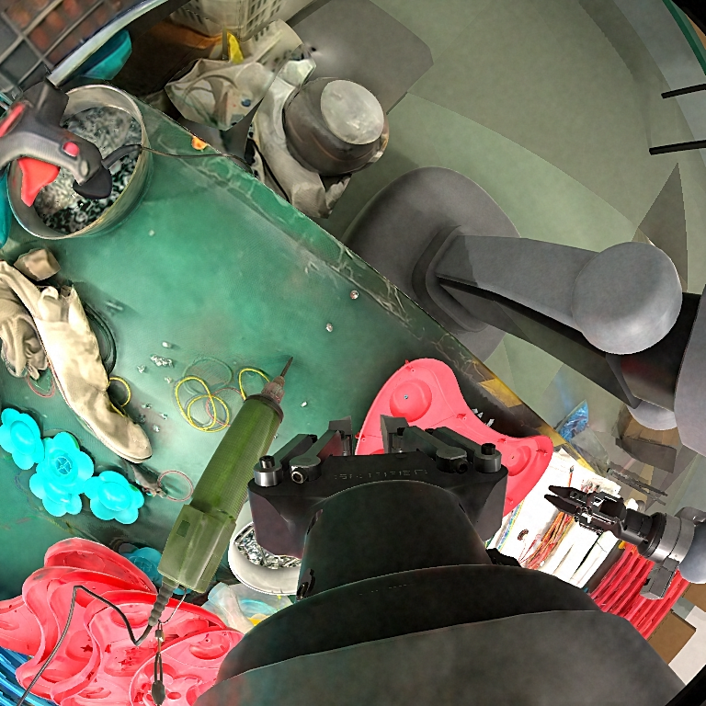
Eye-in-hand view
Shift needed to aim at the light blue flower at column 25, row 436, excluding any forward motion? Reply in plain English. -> 386 mm to the left and 57 mm down, roughly.
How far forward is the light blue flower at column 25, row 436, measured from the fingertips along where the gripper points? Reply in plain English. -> 50 mm.
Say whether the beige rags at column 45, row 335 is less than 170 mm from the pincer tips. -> no
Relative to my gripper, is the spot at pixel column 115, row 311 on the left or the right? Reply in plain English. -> That's left.
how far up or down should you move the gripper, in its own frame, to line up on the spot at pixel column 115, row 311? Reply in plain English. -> Shift 79 mm up to line up.
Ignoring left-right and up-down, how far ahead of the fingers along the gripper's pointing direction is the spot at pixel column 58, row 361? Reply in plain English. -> 47 mm forward.
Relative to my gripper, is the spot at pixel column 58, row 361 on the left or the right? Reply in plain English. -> Left, that's it.
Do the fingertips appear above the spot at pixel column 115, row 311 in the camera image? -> No.
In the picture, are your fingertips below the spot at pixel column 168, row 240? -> Yes.
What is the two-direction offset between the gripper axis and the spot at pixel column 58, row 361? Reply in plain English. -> The alignment correction needed for the spot at pixel column 58, row 361 in the gripper's frame is 301 mm to the left and 32 mm up.
